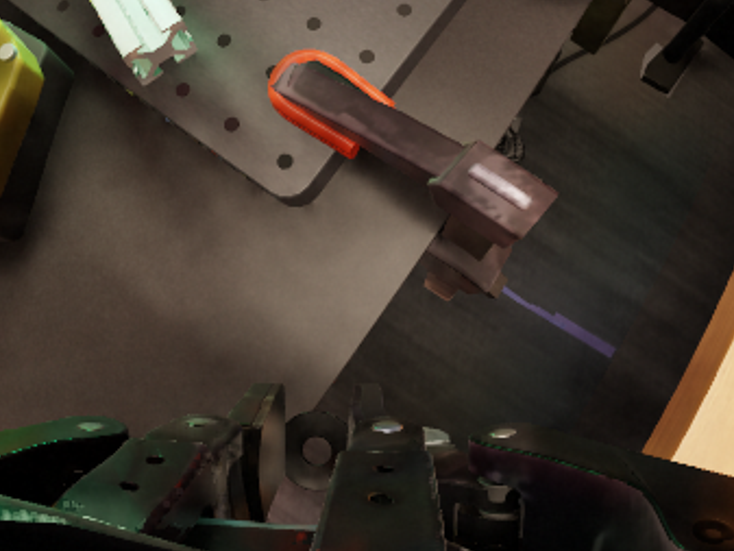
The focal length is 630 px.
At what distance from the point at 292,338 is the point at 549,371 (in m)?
0.905

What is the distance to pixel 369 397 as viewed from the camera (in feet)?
0.439

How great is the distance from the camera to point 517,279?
1075 mm

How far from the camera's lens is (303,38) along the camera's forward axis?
22.9 cm

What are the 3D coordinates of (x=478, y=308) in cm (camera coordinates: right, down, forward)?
(18.9, 5.7, 107.0)

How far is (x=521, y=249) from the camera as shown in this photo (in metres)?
1.082

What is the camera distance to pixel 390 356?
1063 millimetres

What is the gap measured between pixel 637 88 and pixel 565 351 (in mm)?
530

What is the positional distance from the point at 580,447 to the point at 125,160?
0.210 meters

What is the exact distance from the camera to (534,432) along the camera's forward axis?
95 mm

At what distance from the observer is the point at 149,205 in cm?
23.4

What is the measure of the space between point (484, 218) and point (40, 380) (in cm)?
17.9

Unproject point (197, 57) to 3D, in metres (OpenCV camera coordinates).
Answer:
(-0.066, -0.083, 0.229)

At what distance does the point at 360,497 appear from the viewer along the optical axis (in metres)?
0.063

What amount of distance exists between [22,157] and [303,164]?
0.112 meters

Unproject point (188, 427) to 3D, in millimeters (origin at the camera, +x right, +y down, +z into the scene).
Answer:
(-28, 25, 97)

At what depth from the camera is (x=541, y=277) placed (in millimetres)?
1074

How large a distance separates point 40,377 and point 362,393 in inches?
6.15
